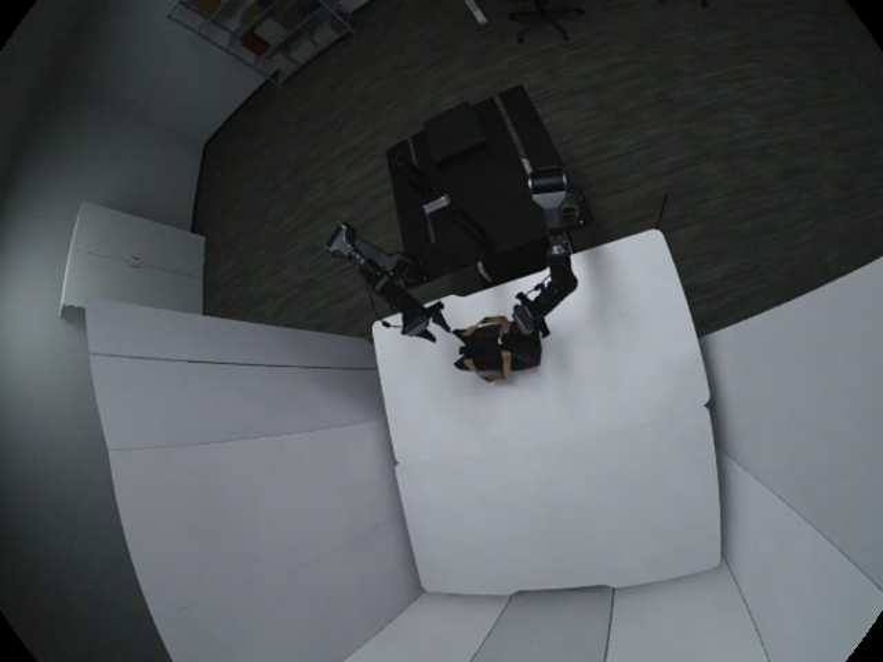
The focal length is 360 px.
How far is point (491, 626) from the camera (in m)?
0.947
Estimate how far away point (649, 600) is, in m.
0.811
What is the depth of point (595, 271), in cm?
111.8
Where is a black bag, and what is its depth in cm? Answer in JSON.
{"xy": [487, 352], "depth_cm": 107.7}
